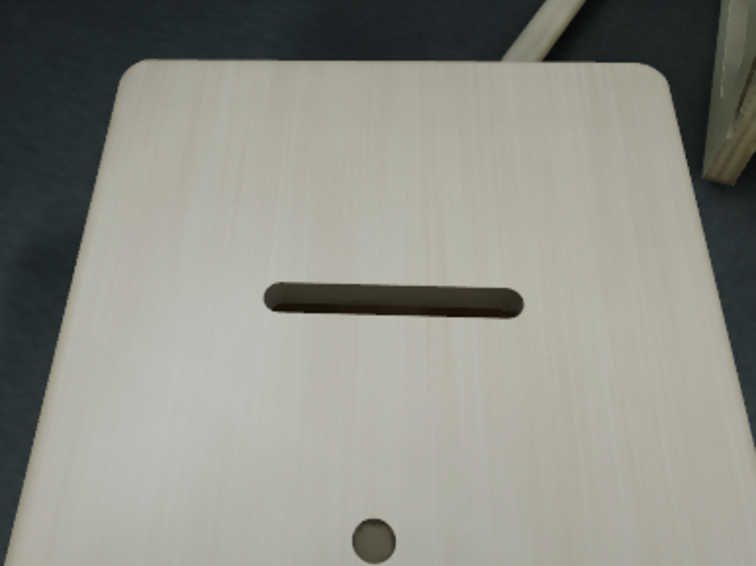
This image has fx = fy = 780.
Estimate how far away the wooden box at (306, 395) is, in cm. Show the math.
Physical size ≈ 14.6 cm
Edges: (45, 395), (742, 395)
Apparent size = 742 − 45 = 697 px
Distance from the camera = focal length × physical size ÷ apparent size = 780 × 14.6 ÷ 697 = 16.3 cm
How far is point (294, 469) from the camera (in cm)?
15.7
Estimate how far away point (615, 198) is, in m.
0.189
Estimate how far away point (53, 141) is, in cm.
34.4
